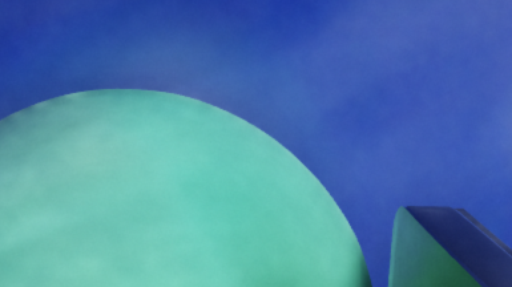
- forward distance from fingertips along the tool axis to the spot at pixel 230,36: 2.3 cm
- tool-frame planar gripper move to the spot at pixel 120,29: right: 0.1 cm / up: 2.7 cm
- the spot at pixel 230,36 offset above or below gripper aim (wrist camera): up: 2.6 cm
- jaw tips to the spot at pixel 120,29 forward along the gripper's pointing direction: 2.4 cm
